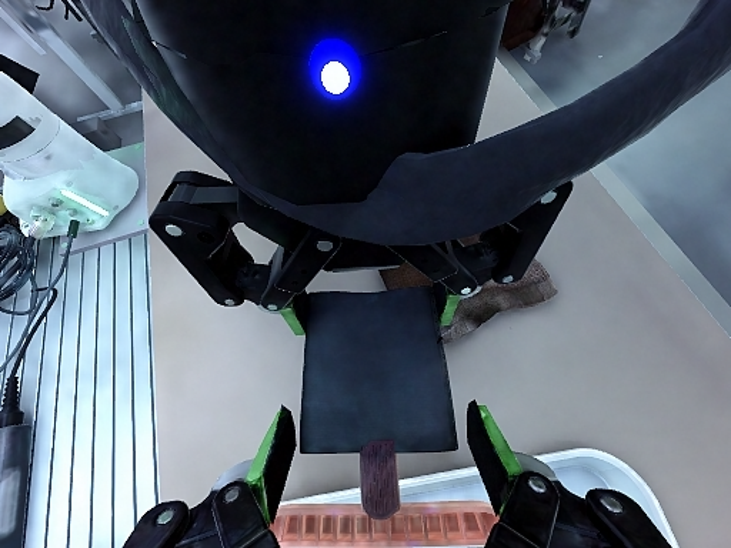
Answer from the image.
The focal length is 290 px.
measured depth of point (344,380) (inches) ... 6.2
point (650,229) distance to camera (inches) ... 51.9
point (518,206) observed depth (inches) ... 2.6
